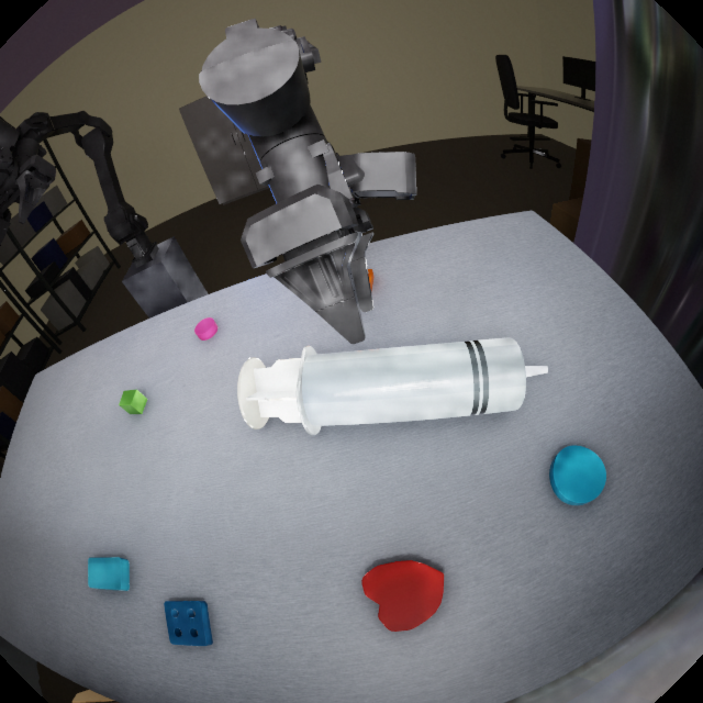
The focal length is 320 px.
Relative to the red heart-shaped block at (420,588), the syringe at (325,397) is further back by 73 millimeters.
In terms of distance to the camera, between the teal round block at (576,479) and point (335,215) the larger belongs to the teal round block at (576,479).
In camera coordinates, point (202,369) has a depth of 402 millimeters.
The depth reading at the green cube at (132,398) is 360 millimeters.
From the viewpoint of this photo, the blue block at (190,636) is 180 millimeters away.
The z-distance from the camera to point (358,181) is 203 millimeters.
